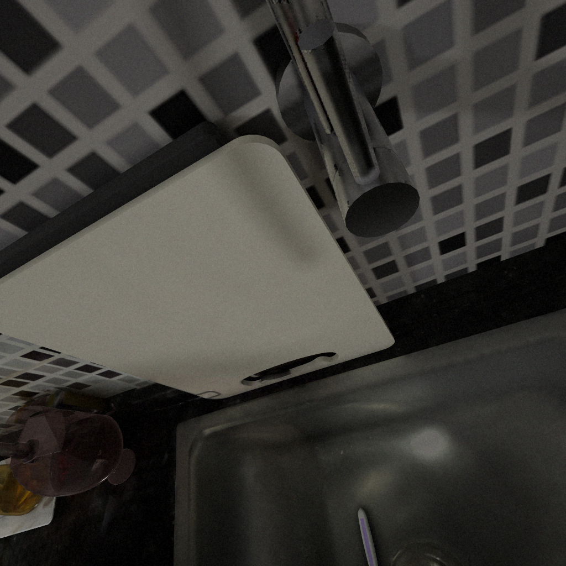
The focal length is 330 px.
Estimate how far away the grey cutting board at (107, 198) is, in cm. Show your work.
Actual span ≈ 1.6 cm
Endpoints: (100, 186), (114, 210)
Span in the image = √((114 - 100)² + (210 - 186)²) = 28 px
Depth = focal length × actual span / span in the image = 330 × 1.6 / 28 = 18.9 cm
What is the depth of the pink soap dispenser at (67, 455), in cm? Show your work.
Actual span ≈ 11.3 cm
Endpoints: (67, 410), (67, 495)
Span in the image = 495 - 410 = 85 px
Depth = focal length × actual span / span in the image = 330 × 11.3 / 85 = 43.9 cm
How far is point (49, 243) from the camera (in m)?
0.214
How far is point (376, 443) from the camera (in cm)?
49.4
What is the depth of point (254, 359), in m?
0.392
